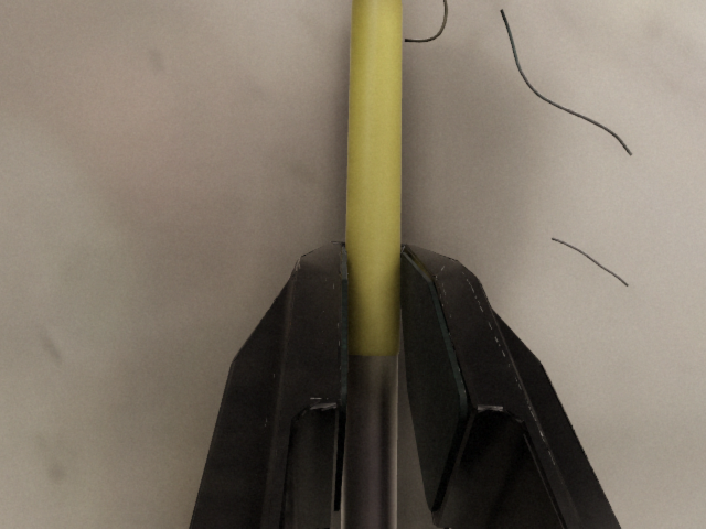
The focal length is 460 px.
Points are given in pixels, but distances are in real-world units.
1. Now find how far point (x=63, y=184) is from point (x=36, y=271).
2.2 cm
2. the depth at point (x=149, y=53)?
11.7 cm
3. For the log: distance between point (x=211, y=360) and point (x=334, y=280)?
5.6 cm
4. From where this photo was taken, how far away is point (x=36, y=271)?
11.1 cm
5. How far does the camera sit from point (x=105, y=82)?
11.6 cm
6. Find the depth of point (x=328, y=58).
11.9 cm
